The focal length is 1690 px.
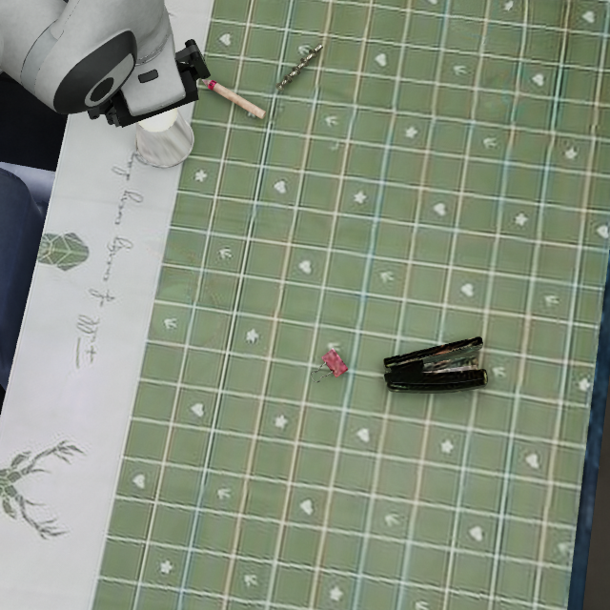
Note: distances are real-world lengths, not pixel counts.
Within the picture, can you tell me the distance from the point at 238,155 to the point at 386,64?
22.0cm

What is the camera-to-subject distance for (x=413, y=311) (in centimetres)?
201.5

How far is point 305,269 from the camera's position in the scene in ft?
6.68

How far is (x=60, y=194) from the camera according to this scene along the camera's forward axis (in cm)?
207.6

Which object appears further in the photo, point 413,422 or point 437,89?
point 437,89

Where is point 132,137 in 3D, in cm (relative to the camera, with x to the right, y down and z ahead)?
(-21.3, -20.7, 209.6)

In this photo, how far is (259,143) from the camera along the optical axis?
6.850ft

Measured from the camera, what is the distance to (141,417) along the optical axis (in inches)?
78.21

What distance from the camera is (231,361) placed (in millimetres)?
2004

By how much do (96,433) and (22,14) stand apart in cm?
52.5

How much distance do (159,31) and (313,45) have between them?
1.247 ft

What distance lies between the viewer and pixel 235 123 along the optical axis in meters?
2.10

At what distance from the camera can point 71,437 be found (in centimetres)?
198.2

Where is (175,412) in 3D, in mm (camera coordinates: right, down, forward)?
(-152, 126, 1987)

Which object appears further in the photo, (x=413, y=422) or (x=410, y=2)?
(x=410, y=2)

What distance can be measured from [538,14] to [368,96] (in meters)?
0.24
